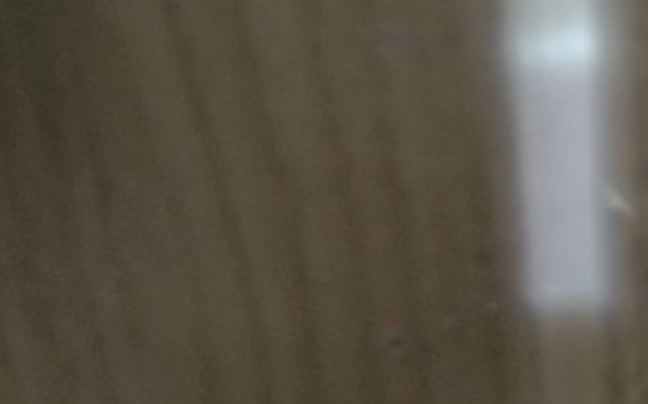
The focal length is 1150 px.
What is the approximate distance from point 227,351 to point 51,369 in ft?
0.084

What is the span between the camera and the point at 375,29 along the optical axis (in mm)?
149

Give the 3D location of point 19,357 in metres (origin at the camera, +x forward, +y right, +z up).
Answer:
(0.166, -0.044, -0.022)

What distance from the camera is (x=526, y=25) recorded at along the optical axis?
14.9cm

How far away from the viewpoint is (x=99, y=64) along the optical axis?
0.150m

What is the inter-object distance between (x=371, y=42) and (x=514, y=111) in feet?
0.071

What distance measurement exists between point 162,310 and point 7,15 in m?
0.046

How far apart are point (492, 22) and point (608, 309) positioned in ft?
0.153

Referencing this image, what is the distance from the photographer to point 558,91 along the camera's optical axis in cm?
15.2

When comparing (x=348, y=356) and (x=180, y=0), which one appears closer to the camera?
(x=180, y=0)

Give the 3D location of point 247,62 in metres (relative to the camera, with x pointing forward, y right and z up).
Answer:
(0.150, -0.010, 0.018)

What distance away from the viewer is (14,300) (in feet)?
0.533

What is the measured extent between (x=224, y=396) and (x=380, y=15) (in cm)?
6.1

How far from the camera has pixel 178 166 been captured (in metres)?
0.155

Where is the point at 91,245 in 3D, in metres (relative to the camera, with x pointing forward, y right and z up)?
(0.159, -0.032, -0.006)

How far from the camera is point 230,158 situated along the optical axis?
0.508 feet

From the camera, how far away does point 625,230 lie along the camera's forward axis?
0.527ft

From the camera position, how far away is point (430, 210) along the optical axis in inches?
6.24

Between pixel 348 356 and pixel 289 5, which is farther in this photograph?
pixel 348 356

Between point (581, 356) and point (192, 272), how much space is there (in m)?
0.058
